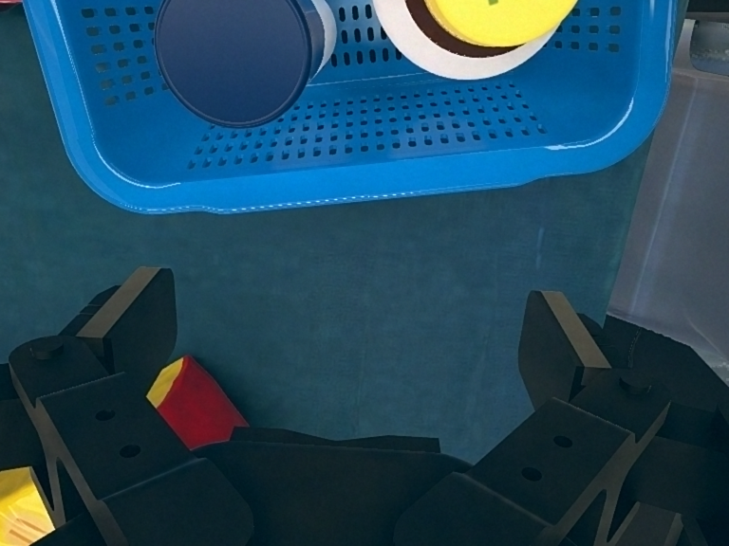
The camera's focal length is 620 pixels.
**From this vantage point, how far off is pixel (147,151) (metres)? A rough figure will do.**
About 0.31 m.

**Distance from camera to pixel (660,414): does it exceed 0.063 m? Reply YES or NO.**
YES

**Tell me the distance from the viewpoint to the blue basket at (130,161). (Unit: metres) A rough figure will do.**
Its depth is about 0.29 m.

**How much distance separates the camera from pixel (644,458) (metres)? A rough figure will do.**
Around 0.10 m.

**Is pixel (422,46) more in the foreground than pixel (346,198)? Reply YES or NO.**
YES

